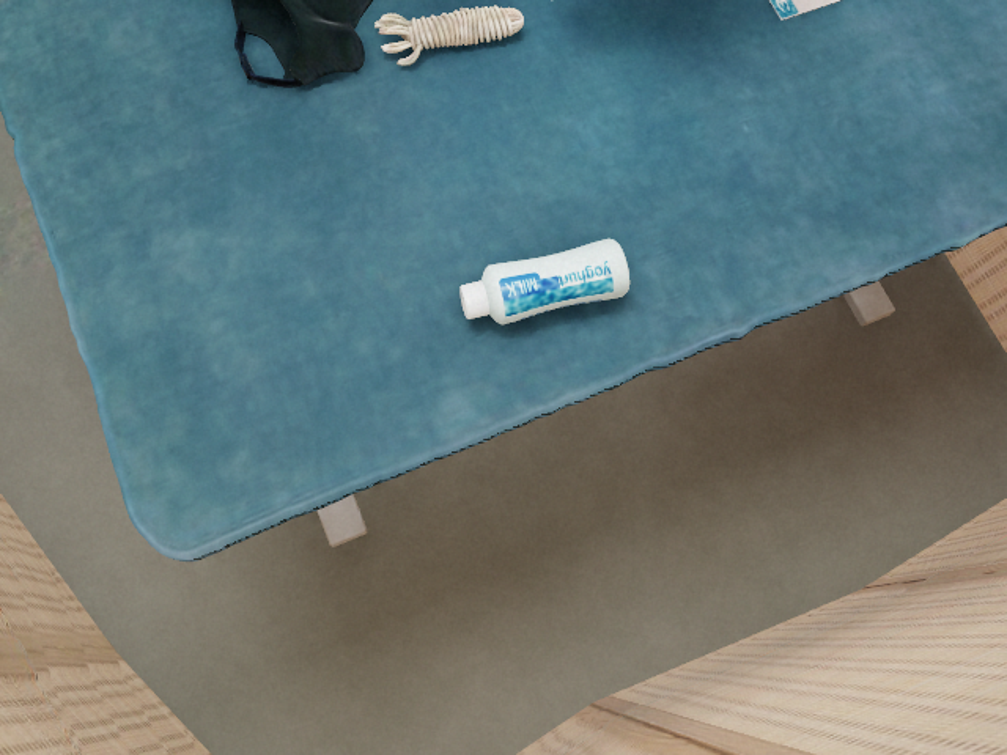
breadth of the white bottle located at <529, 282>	5.6 cm
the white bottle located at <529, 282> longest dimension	15.0 cm
